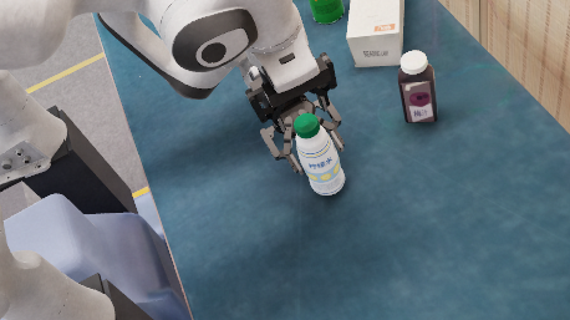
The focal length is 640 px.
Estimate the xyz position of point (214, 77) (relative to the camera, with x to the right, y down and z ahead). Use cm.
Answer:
(-12.6, -14.7, 113.1)

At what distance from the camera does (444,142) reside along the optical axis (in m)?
1.192

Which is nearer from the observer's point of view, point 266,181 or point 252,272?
point 252,272

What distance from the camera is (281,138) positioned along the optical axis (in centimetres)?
129.2

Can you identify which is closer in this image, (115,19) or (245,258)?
(115,19)

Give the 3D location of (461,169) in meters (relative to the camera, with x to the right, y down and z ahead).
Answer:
(0.310, 0.017, 1.153)

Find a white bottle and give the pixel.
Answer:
[321,161]

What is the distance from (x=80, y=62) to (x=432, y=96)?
6.609 feet

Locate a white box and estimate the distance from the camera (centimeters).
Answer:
(385, 40), 127.0 centimeters

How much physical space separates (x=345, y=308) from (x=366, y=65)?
520 millimetres

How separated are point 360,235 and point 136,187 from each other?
1343 mm

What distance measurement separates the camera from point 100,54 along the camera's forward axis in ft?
9.060

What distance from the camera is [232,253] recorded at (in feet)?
3.857

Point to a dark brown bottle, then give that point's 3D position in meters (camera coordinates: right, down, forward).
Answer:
(416, 107), at (0.240, -0.096, 1.189)

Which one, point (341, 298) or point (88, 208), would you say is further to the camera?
point (88, 208)

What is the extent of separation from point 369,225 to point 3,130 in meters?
0.798

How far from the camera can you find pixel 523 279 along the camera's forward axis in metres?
1.023

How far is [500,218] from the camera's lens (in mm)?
1086

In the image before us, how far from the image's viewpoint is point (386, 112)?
1.262 meters

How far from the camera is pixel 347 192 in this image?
3.890ft
